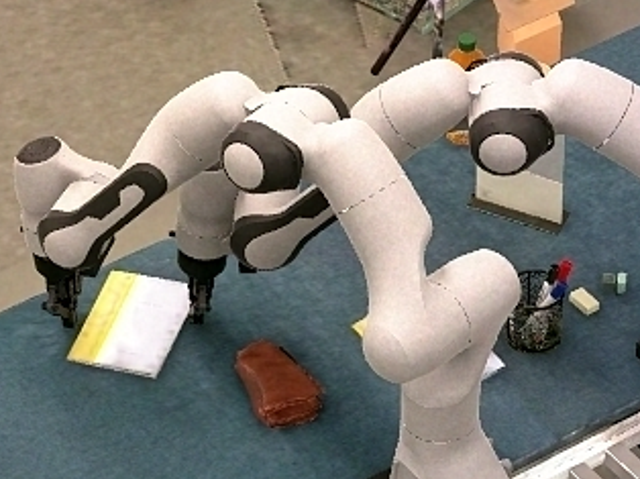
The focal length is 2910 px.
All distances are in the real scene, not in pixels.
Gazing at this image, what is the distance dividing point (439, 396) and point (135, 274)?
29.11 inches

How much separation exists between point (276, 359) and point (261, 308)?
0.136 meters

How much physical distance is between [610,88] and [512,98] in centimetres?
13.8

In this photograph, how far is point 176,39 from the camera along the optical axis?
623.4 cm

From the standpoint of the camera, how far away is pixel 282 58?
6.184 metres

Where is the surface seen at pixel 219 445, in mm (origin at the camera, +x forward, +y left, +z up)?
(4306, 149, -305)

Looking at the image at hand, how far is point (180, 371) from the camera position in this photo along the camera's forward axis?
174.08 inches

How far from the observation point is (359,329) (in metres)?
4.482

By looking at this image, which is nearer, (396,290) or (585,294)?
(396,290)

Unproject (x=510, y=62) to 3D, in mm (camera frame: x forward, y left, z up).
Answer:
(4186, -274, 255)

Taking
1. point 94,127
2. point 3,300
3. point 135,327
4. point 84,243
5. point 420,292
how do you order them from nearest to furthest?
point 420,292
point 84,243
point 135,327
point 3,300
point 94,127

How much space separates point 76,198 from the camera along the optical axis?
13.840ft

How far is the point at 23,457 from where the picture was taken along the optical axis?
4290mm

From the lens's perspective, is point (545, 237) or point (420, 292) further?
point (545, 237)

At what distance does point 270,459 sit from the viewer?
4.283m

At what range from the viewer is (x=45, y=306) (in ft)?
14.414

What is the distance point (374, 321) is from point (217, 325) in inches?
24.32
